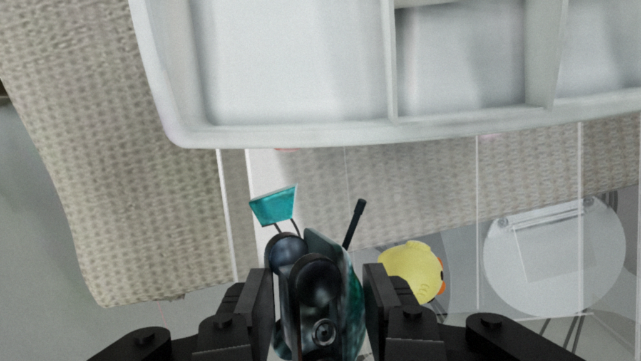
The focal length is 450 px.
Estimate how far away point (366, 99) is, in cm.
19.5
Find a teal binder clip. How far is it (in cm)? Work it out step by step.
Pixel: (278, 206)
Edge pixels: (253, 212), (294, 210)
Apparent size = √((294 − 253)² + (212 − 210)²) = 41 px
Real size ≈ 2.4 cm
Distance from the camera = focal length × real size / apparent size = 450 × 2.4 / 41 = 26.3 cm
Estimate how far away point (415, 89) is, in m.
0.193
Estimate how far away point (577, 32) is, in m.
0.185
